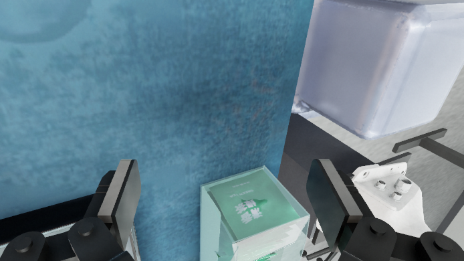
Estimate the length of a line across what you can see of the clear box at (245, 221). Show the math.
Actual span ~ 13.5 cm
Edge pixels: (199, 219), (308, 225)
Span in the image = sqrt((308 - 199)**2 + (225 - 219)**2) = 109 px
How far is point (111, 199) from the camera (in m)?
0.112
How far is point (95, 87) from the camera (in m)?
0.238
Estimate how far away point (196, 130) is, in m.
0.307
